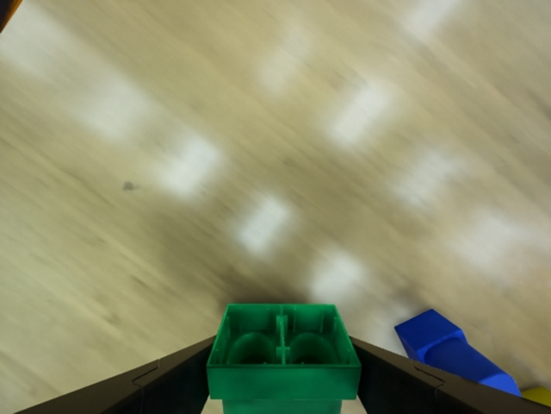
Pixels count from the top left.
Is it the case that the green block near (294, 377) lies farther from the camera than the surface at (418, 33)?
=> No
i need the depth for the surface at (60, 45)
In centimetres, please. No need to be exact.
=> Approximately 11 cm
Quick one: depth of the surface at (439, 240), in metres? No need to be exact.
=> Approximately 0.12 m
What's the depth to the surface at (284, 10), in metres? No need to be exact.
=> Approximately 0.11 m
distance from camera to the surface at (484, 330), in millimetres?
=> Approximately 120 mm
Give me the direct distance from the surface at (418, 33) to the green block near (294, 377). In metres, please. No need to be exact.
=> Approximately 0.21 m
